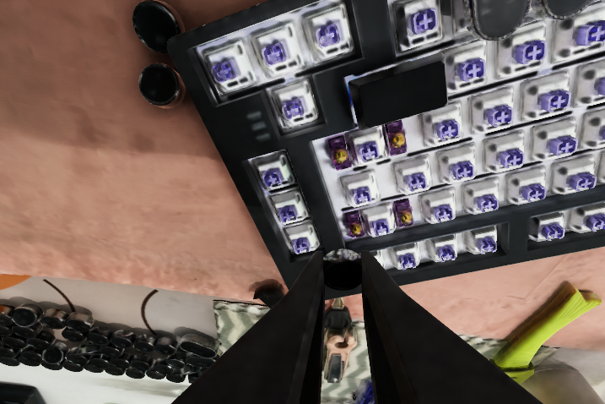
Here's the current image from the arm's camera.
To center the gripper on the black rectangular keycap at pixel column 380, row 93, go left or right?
right
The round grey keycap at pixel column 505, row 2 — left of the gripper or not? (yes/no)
No
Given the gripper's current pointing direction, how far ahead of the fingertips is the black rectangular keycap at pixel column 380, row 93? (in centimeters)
1.7
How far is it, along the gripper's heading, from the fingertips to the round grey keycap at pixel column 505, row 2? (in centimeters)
2.1
